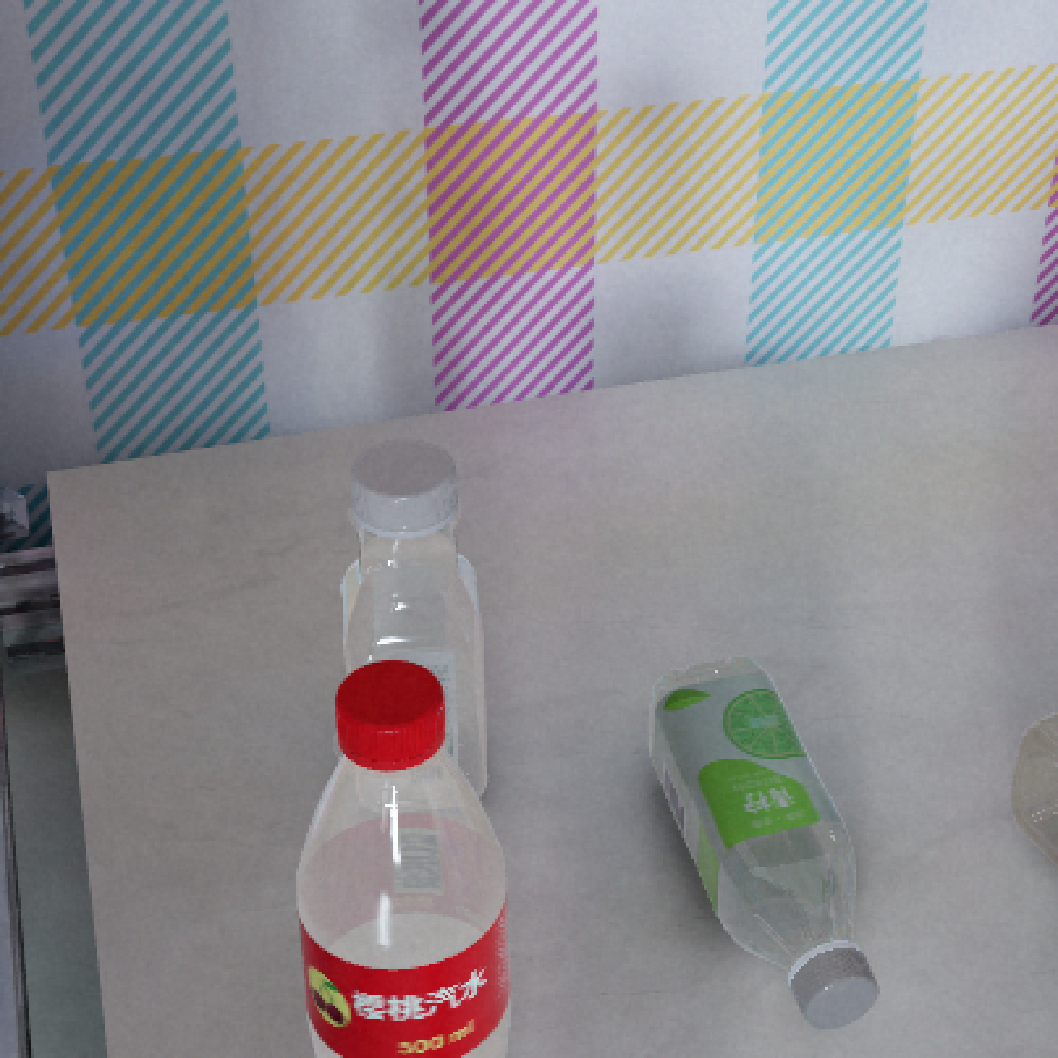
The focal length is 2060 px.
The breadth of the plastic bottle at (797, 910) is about 6 cm.
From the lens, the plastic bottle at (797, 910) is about 78 cm away.
